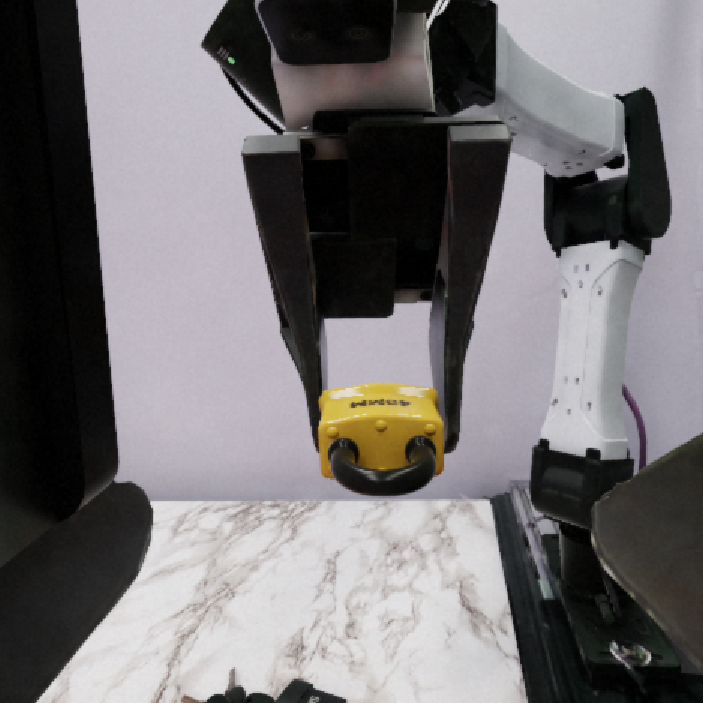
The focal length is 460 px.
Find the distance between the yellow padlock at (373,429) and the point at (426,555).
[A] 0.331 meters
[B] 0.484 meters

B

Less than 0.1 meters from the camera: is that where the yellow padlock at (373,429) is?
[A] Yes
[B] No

B

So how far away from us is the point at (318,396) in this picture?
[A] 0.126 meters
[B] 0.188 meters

B

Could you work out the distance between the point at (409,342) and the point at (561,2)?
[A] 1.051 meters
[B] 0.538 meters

B

